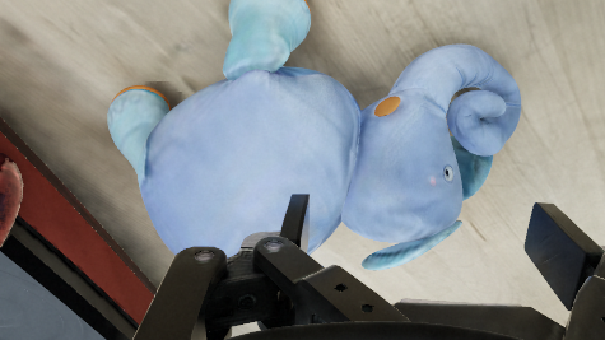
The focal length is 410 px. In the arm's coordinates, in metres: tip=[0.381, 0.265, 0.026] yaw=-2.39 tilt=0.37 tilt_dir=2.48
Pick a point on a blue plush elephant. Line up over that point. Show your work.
Blue plush elephant: at (376, 181)
Where the gripper would land: (389, 103)
Offset right in the picture ~ -0.007 m
Offset up in the picture ~ -0.030 m
Picture right, in the arm's axes = (cos(yaw), sin(yaw)) = (cos(-2.39), sin(-2.39)) = (-0.731, -0.683)
Picture up, in the arm's axes = (-sin(yaw), cos(yaw)) = (0.683, -0.731)
Move = offset right * picture right + offset up * picture up = -0.007 * (-0.731, -0.683) + (-0.030) * (0.683, -0.731) = (-0.015, 0.027) m
Goal = tip + move = (0.381, 0.265) + (-0.015, 0.027) = (0.366, 0.292) m
Length of the move = sqrt((-0.015)**2 + 0.027**2) = 0.031 m
Already lined up (within 0.02 m)? 0.031 >= 0.02, so no
